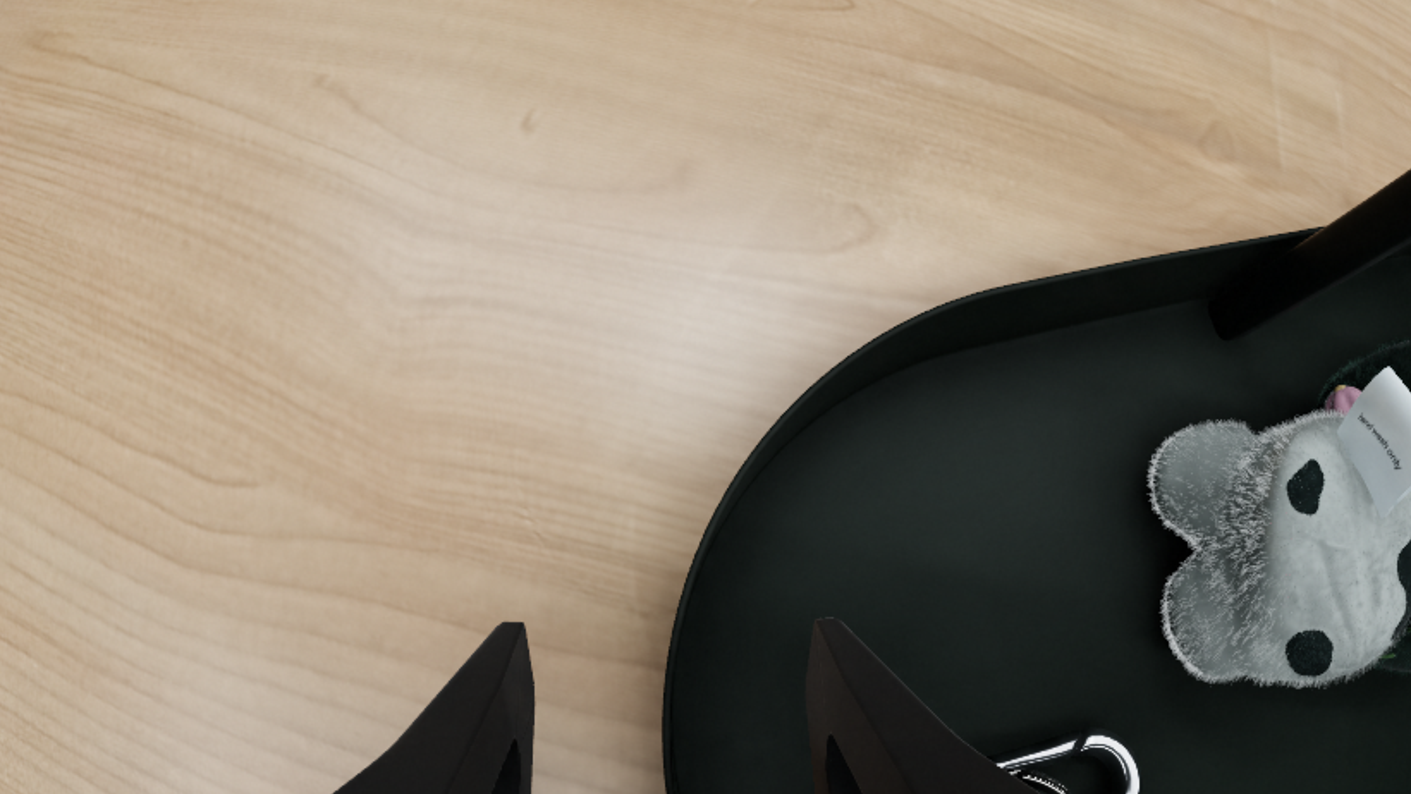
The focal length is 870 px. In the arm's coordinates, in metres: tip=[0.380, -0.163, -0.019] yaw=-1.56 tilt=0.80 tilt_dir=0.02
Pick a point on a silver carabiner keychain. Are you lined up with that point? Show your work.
Silver carabiner keychain: pixel (1093, 746)
Going straight down, the gripper lands at: (669, 655)
Gap right in the picture ≈ 0.078 m
Gap up in the picture ≈ -0.023 m
Picture right, in the arm's axes = (cos(yaw), sin(yaw)) = (cos(-1.56), sin(-1.56)) = (0.011, -1.000)
Picture up, in the arm's axes = (-sin(yaw), cos(yaw)) = (1.000, 0.011)
Move = gap right × picture right + gap up × picture up = 0.078 × (0.011, -1.000) + (-0.023) × (1.000, 0.011) = (-0.022, -0.078) m
Goal = tip + move = (0.380, -0.163) + (-0.022, -0.078) = (0.358, -0.241) m
Length of the move = √((-0.022)² + (-0.078)²) = 0.081 m
Lined up (within 0.02 m)? 0.081 ≥ 0.02, so no
